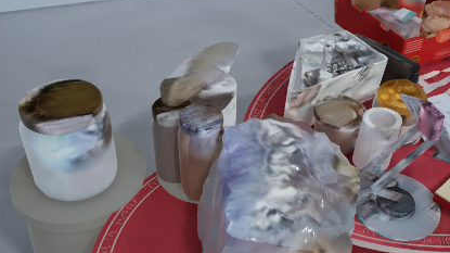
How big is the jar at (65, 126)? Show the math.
Actual size ≈ 21.6 cm
Edge pixels: (56, 80), (80, 199)
Size in pixels = √((80 - 56)² + (199 - 80)²) = 121 px
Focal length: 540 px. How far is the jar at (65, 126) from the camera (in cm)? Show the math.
Depth = focal length × actual size / size in pixels = 540 × 21.6 / 121 = 96.4 cm
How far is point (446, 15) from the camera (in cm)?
134.5
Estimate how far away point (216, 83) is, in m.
1.019
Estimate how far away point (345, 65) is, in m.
1.058
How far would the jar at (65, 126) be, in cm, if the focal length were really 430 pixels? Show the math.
Depth = focal length × actual size / size in pixels = 430 × 21.6 / 121 = 76.8 cm
